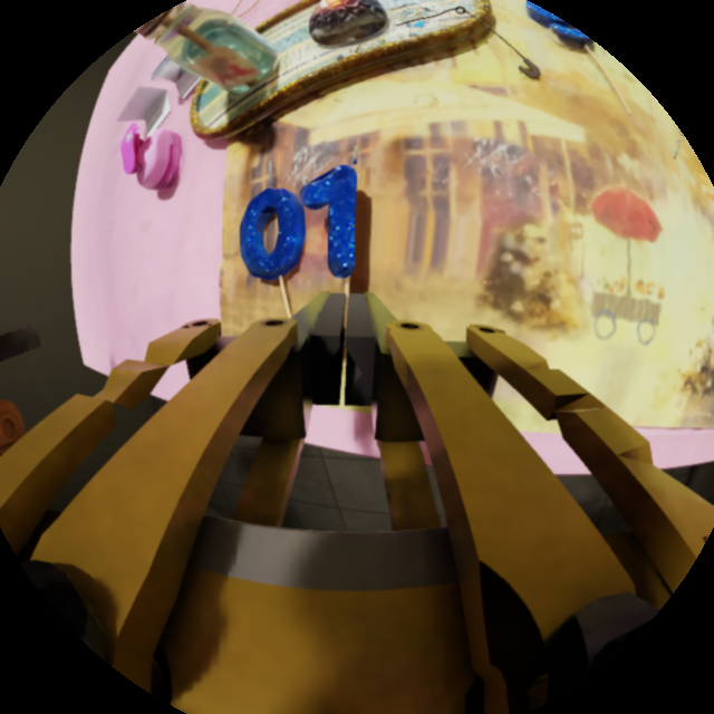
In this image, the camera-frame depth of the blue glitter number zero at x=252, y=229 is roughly 14.1 cm.
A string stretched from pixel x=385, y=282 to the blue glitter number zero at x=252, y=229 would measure 8.6 cm.
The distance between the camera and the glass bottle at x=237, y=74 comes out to 9.7 cm.
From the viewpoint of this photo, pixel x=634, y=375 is 9.2 cm away.
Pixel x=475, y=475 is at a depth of 1.8 cm.
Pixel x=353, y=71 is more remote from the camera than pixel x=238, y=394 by 7.0 cm.
